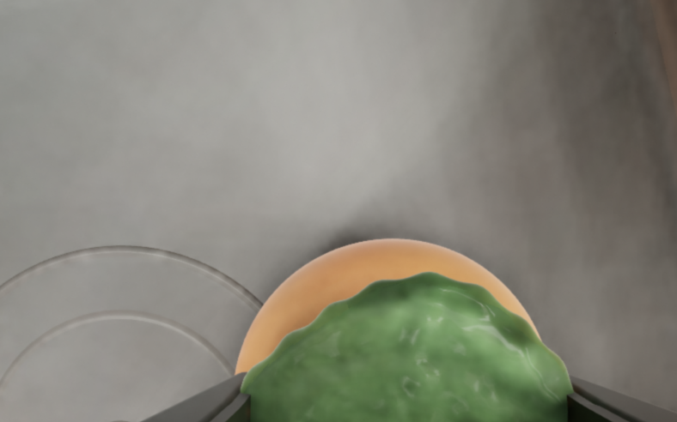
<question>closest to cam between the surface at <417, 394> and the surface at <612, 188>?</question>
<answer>surface at <417, 394></answer>
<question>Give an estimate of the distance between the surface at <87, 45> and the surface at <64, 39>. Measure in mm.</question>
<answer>3</answer>
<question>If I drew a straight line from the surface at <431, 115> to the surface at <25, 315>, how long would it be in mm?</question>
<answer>65</answer>
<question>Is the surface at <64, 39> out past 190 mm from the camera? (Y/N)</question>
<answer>N</answer>
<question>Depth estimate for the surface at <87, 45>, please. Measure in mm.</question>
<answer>134</answer>
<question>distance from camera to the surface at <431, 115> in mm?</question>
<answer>133</answer>
